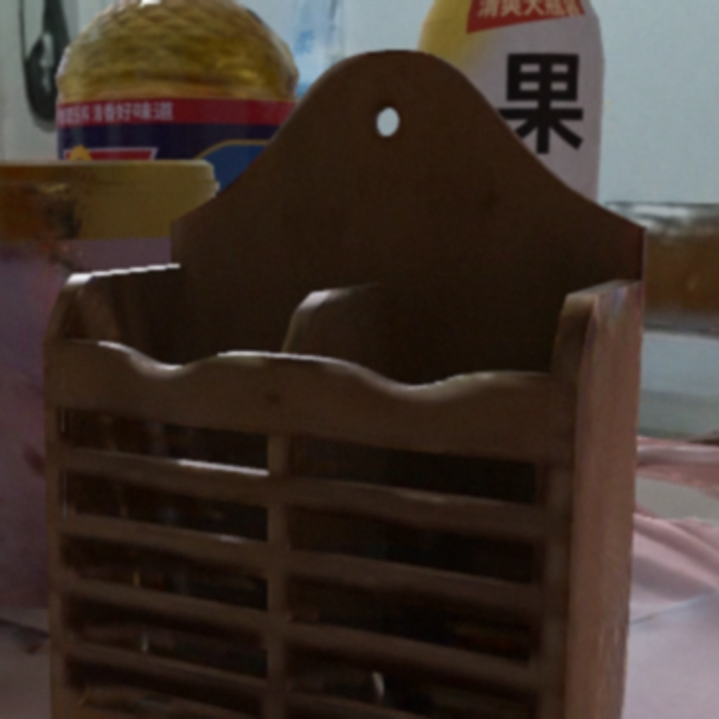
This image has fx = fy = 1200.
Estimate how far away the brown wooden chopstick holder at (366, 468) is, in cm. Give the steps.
Actual size ≈ 14.9 cm
Edge pixels: (44, 384), (640, 384)
Size in the image = 640 - 44 = 596 px
Depth = focal length * actual size / size in the image = 1200 * 14.9 / 596 = 30.0 cm
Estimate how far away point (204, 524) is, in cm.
37.5
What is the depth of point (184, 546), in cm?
30.2
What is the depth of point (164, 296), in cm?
35.6
